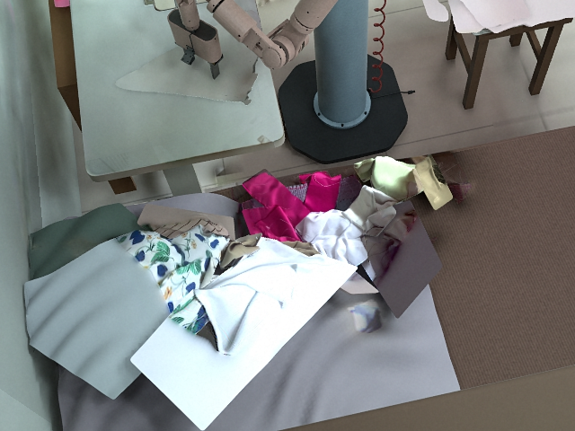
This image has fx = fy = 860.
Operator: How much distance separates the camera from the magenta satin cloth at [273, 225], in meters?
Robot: 2.55 m
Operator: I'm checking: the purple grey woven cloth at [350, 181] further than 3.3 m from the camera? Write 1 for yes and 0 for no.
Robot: 0
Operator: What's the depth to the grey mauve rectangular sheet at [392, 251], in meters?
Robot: 2.48 m
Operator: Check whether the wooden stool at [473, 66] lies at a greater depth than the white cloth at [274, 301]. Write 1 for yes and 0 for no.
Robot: 1
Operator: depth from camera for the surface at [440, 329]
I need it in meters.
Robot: 2.45 m
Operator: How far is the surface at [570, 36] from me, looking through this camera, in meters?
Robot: 3.31 m
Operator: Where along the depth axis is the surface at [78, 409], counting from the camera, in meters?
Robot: 2.14 m
